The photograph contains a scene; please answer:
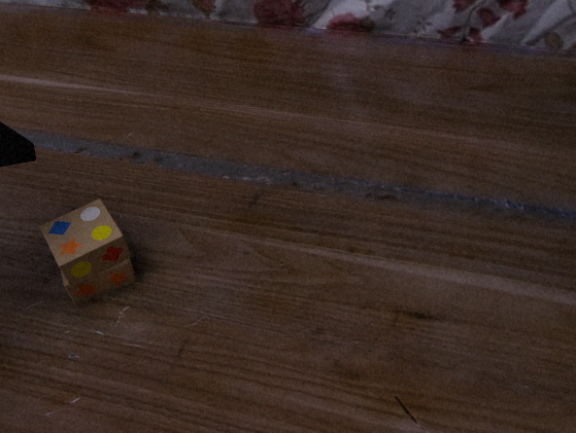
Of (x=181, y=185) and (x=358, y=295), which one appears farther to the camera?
(x=181, y=185)

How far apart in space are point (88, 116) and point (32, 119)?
0.062 metres

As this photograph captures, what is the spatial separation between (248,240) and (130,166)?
0.157 m

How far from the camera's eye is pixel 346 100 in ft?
2.014

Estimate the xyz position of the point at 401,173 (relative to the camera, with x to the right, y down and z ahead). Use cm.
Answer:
(10.2, -3.8, 52.9)

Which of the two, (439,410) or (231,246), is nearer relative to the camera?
(439,410)

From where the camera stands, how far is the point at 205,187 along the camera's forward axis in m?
0.537

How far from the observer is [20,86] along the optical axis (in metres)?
0.683

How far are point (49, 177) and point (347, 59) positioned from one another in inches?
13.56

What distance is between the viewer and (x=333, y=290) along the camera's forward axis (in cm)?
44.5

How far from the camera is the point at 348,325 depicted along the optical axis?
422mm

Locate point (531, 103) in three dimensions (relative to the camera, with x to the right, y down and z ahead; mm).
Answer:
(243, -112, 586)

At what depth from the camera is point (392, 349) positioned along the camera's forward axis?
1.331 ft

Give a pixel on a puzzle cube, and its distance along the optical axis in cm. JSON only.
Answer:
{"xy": [90, 270], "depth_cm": 43.6}

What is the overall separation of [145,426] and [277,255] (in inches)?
6.41

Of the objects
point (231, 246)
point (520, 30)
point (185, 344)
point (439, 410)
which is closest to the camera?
point (439, 410)

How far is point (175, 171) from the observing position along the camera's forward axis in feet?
1.821

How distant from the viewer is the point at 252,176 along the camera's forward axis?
54.2cm
